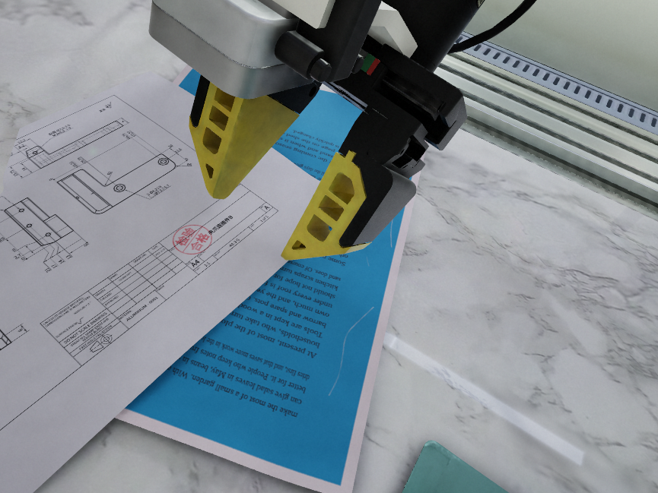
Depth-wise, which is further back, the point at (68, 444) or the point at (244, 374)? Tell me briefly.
Farther: the point at (244, 374)

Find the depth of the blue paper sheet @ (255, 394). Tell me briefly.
22.5 cm or so.

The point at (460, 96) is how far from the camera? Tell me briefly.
About 16.0 cm from the camera.

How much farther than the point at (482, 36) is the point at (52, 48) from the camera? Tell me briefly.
Something like 13.0 cm.

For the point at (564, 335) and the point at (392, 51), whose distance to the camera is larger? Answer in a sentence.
It would be the point at (564, 335).

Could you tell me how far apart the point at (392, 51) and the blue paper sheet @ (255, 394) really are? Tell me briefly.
Approximately 16.8 cm.

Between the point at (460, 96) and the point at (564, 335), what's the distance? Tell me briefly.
approx 18.7 cm

